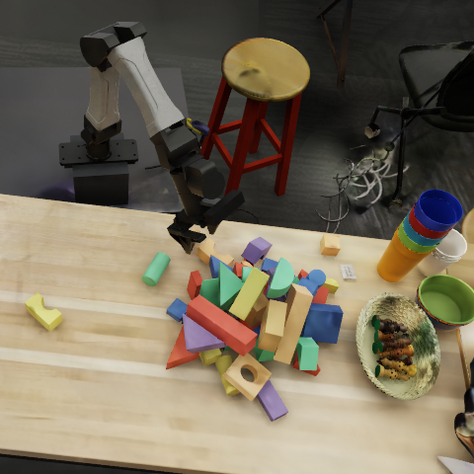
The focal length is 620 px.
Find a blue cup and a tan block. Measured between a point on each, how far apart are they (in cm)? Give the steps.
Blue cup: at (442, 210), depth ≈ 130.2 cm
Tan block: at (274, 327), depth ≈ 119.0 cm
Difference in the image plane ≈ 43.9 cm
Depth difference = 130.2 − 119.0 = 11.2 cm
Distance = √(difference in the image plane² + depth difference²) = √(43.9² + 11.2²) = 45.3 cm
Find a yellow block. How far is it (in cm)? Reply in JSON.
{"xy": [221, 361], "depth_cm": 126.7}
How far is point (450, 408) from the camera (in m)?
1.287
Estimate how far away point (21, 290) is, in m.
1.356
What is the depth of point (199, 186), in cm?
117.9
